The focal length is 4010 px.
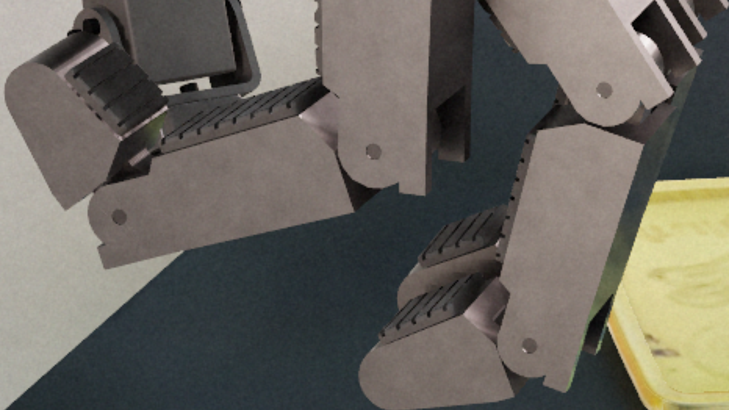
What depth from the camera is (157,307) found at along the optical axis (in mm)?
1194

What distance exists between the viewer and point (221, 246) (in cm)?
122.2

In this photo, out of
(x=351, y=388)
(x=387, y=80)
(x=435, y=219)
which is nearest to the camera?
(x=387, y=80)

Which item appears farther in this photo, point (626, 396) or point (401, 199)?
point (401, 199)

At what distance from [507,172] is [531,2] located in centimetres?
55.3

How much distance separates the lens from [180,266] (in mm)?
1212

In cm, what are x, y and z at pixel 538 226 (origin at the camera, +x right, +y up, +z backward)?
(3.2, -0.4, -72.8)

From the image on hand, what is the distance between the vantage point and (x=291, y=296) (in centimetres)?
120.4

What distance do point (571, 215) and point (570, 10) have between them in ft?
0.126

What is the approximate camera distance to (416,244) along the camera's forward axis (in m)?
1.231

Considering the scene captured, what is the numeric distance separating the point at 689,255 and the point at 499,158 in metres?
0.078

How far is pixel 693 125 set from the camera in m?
1.298

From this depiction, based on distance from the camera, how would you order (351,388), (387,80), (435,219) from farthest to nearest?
(435,219) → (351,388) → (387,80)

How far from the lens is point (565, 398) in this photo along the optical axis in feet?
3.847

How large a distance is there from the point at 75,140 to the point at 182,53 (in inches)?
3.79

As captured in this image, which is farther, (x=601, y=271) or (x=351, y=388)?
(x=351, y=388)

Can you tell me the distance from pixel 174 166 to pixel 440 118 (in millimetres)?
48

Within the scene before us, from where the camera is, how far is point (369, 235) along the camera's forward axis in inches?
48.56

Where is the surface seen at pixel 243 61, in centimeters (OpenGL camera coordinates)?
(-2.5, 2.9, -82.5)

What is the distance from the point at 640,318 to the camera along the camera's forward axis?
120.1cm

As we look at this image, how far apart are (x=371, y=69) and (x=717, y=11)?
0.092 meters

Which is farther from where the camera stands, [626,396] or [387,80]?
[626,396]

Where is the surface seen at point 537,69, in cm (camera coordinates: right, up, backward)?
(5.7, 4.5, -131.9)
